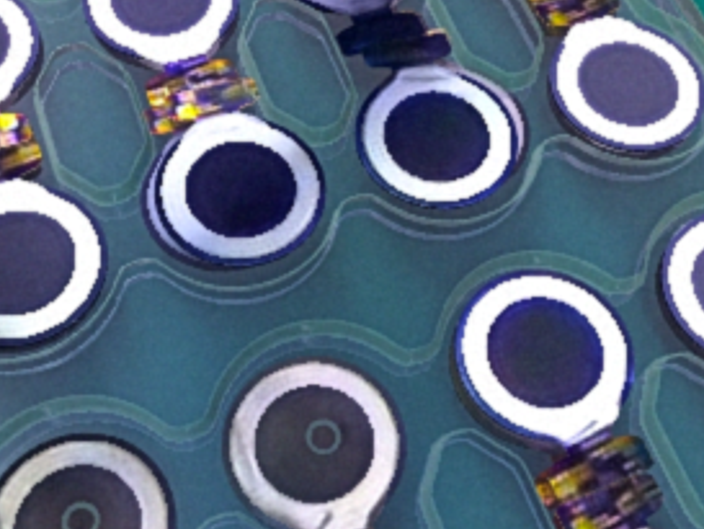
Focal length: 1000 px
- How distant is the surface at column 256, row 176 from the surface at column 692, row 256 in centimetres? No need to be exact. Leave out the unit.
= 11
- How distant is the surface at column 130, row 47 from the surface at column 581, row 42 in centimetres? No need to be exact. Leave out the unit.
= 13
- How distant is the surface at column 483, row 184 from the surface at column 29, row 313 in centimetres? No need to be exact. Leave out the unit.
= 12
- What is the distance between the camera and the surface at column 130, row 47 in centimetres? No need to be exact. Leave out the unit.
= 27
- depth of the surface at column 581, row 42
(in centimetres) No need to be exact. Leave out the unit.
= 28
